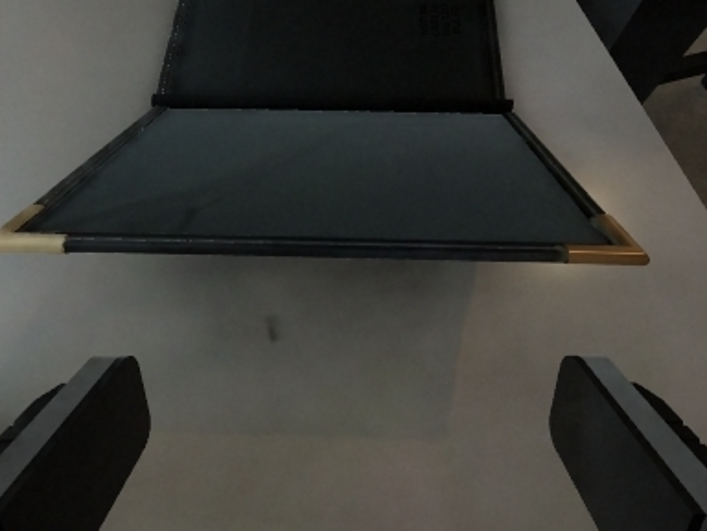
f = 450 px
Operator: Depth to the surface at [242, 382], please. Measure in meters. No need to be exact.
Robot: approximately 0.22 m
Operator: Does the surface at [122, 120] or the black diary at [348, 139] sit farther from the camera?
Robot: the surface at [122, 120]
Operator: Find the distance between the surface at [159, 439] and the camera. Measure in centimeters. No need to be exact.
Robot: approximately 21 cm
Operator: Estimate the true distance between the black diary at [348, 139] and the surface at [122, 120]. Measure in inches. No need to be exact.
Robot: approximately 6 in
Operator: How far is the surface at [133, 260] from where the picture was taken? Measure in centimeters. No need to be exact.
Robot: approximately 25 cm
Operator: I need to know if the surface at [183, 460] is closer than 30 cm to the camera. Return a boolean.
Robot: true
